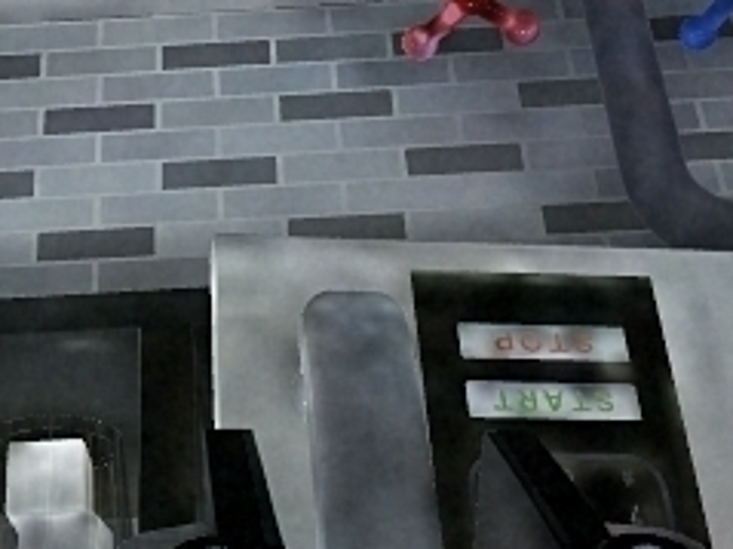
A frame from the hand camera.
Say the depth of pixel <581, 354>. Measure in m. 0.222 meters
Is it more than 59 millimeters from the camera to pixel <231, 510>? yes
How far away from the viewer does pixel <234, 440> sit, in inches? 6.1 inches
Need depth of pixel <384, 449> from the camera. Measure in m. 0.172 meters
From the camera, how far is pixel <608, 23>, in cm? 37.8 centimeters
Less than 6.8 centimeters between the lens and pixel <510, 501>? no
